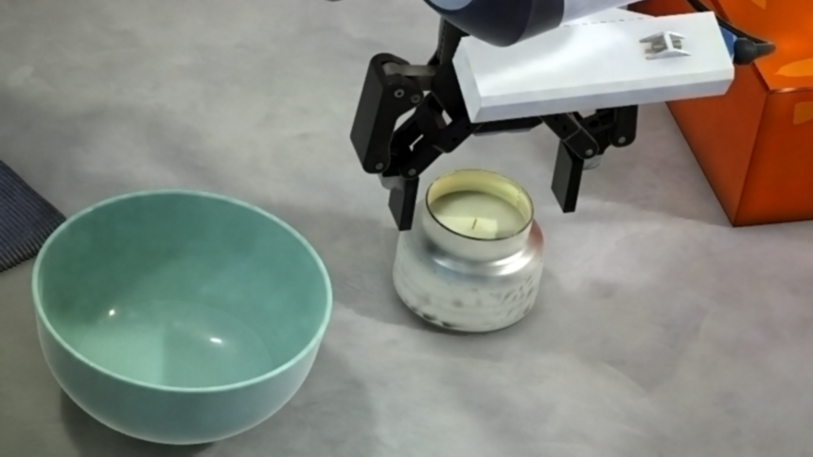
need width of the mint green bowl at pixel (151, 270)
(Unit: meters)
0.15 m.

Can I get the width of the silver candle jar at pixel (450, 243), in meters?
0.08 m.

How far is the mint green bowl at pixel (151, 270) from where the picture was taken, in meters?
1.46 m.

